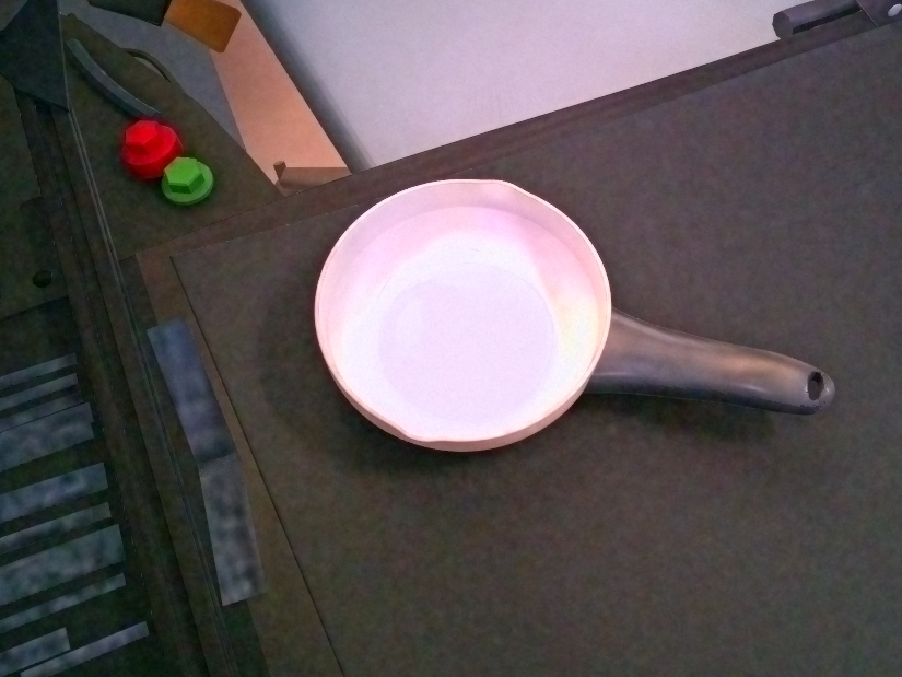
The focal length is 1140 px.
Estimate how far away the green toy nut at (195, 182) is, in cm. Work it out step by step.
Actual size ≈ 2.9 cm
Endpoints: (163, 178), (213, 185)
Apparent size = √((213 − 163)² + (185 − 178)²) = 50 px
Distance = focal length × actual size ÷ apparent size = 1140 × 2.9 ÷ 50 = 66.1 cm
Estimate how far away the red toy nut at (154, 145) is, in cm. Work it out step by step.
Actual size ≈ 3.2 cm
Endpoints: (127, 165), (174, 131)
Apparent size = √((174 − 127)² + (165 − 131)²) = 58 px
Distance = focal length × actual size ÷ apparent size = 1140 × 3.2 ÷ 58 = 62.9 cm
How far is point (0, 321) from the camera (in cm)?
48.1
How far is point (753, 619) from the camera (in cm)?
42.2
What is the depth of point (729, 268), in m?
0.499
